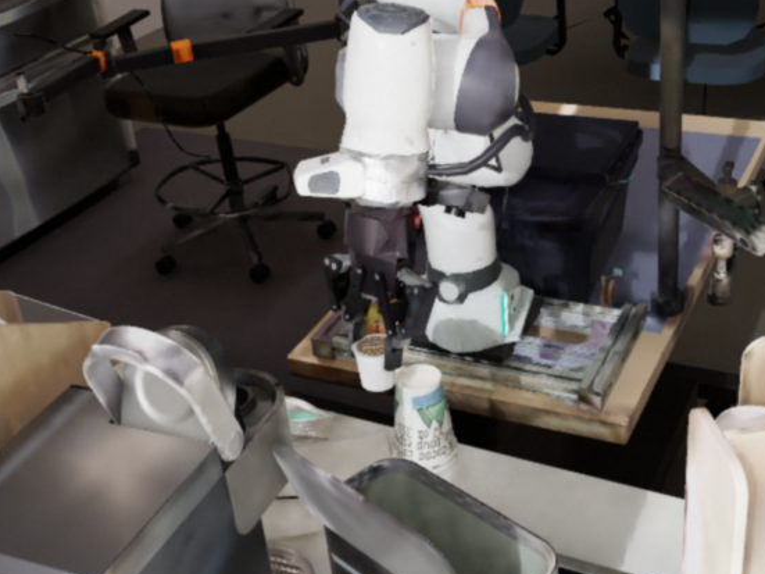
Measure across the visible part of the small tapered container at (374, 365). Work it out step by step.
Real size: about 6.1 cm
Edges: (367, 335), (381, 391)
Apparent size = sqrt((381 - 367)^2 + (391 - 335)^2) = 58 px
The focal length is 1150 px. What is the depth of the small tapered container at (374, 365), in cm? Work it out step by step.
Distance = focal length * real size / apparent size = 1150 * 6.1 / 58 = 120.9 cm
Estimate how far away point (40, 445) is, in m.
1.075
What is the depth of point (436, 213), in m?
1.761
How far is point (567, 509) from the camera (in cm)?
142.2
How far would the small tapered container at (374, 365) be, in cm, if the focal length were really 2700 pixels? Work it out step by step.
Distance = focal length * real size / apparent size = 2700 * 6.1 / 58 = 284.0 cm
